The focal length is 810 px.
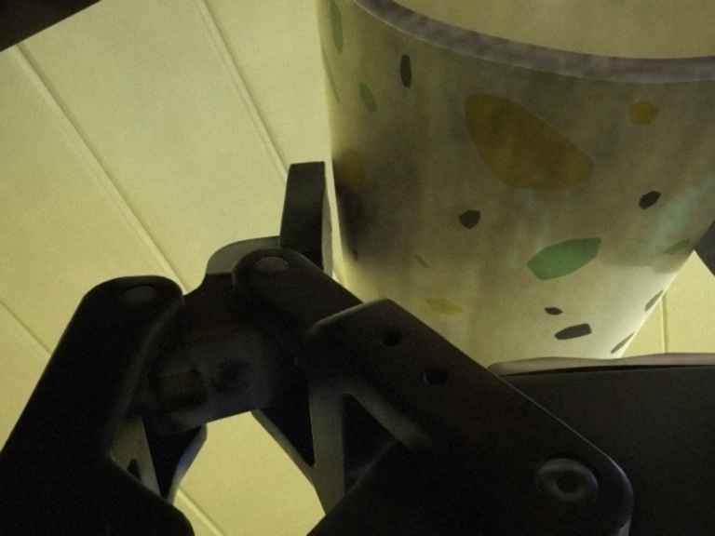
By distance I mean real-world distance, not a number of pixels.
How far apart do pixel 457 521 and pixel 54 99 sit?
35.3cm

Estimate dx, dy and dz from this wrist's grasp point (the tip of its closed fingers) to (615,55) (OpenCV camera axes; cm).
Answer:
(2.5, -2.7, 0.2)

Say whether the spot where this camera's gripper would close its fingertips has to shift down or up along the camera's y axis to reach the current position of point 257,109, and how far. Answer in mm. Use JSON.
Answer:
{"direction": "up", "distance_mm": 66}

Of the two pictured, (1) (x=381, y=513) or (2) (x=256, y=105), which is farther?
(2) (x=256, y=105)

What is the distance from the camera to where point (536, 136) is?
0.340ft

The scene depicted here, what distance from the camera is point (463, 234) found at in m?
0.12

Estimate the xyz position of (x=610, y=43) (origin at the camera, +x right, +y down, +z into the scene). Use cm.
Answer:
(5.4, -4.8, 17.2)

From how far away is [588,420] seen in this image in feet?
0.30

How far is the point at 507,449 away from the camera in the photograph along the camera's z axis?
0.257 feet

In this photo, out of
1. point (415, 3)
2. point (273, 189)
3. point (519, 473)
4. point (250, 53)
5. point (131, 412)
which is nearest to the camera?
point (519, 473)

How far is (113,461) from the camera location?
8.5 cm

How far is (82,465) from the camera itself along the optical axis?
84 millimetres

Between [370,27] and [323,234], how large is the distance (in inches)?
1.48

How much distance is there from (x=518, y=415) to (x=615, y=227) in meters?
0.04

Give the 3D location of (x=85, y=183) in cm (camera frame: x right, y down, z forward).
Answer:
(-13.7, -4.2, 40.9)

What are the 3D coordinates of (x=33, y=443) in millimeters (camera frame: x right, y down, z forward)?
(-35, 19, 88)

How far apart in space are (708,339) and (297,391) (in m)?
0.75

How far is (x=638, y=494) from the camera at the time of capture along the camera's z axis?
0.08 m

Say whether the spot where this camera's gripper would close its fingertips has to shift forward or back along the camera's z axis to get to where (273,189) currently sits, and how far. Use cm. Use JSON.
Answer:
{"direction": "forward", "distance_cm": 29.1}

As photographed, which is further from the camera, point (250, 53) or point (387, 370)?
point (250, 53)

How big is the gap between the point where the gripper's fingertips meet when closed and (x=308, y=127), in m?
0.29

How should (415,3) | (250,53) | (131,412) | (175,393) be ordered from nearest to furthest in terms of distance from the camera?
(131,412), (175,393), (415,3), (250,53)

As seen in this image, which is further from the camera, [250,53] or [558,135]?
[250,53]

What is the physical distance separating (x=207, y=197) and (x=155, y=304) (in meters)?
0.34

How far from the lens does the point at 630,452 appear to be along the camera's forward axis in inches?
3.39

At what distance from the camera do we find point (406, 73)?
10.7 cm

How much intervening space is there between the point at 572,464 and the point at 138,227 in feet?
1.28
